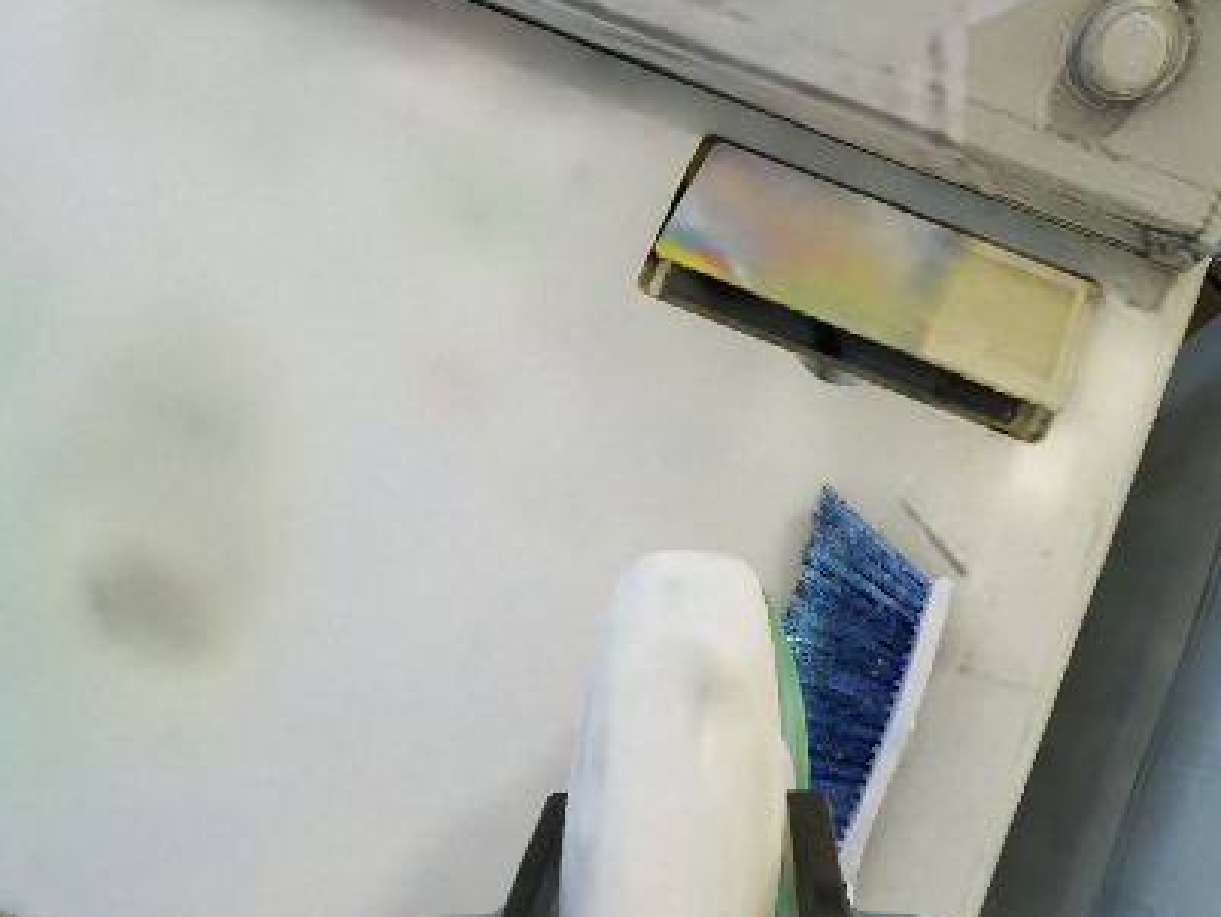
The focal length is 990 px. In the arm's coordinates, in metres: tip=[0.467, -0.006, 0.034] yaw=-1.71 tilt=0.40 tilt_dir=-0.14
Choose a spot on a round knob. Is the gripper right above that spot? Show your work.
Round knob: pixel (1146, 56)
Spot straight below the gripper: (696, 823)
Gap right in the image ≈ 0.182 m
Gap up in the image ≈ 0.287 m
Image right, in the arm's axes = (cos(yaw), sin(yaw)) = (cos(-1.71), sin(-1.71)) = (-0.139, -0.990)
Image up, in the arm's axes = (-sin(yaw), cos(yaw)) = (0.990, -0.139)
Move = gap right × image right + gap up × image up = 0.182 × (-0.139, -0.990) + 0.287 × (0.990, -0.139) = (0.259, -0.220) m
New position = tip + move = (0.467, -0.006) + (0.259, -0.220) = (0.726, -0.226) m
Length of the move = √(0.259² + (-0.220)²) = 0.340 m
Lined up (within 0.02 m)? 0.340 ≥ 0.02, so no
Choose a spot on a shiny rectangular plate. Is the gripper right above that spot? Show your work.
Shiny rectangular plate: pixel (915, 277)
Spot straight below the gripper: (696, 823)
Gap right in the image ≈ 0.098 m
Gap up in the image ≈ 0.229 m
Image right, in the arm's axes = (cos(yaw), sin(yaw)) = (cos(-1.71), sin(-1.71)) = (-0.139, -0.990)
Image up, in the arm's axes = (-sin(yaw), cos(yaw)) = (0.990, -0.139)
Move = gap right × image right + gap up × image up = 0.098 × (-0.139, -0.990) + 0.229 × (0.990, -0.139) = (0.213, -0.129) m
New position = tip + move = (0.467, -0.006) + (0.213, -0.129) = (0.680, -0.135) m
Length of the move = √(0.213² + (-0.129)²) = 0.249 m
Lined up (within 0.02 m)? 0.249 ≥ 0.02, so no
